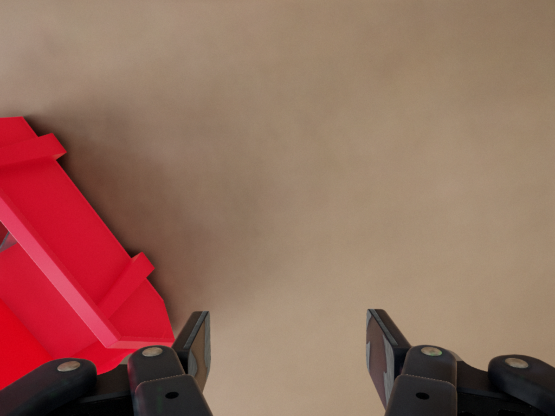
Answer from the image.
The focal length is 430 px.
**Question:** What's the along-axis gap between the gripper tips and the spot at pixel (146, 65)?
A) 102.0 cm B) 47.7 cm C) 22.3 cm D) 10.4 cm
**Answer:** D)

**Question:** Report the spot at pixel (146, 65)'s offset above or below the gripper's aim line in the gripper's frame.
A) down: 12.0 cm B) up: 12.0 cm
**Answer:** B)

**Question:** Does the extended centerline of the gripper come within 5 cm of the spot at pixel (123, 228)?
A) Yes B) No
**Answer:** B)

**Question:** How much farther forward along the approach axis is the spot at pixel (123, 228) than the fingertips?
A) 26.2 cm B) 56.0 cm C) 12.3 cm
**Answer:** C)

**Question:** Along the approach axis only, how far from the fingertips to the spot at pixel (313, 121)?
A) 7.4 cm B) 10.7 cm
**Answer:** B)

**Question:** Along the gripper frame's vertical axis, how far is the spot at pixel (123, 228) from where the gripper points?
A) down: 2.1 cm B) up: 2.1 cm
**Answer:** B)

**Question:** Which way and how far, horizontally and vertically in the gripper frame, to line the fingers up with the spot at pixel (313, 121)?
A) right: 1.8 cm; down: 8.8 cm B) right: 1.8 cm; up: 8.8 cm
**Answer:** B)

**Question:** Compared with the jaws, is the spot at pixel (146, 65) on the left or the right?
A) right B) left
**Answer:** B)

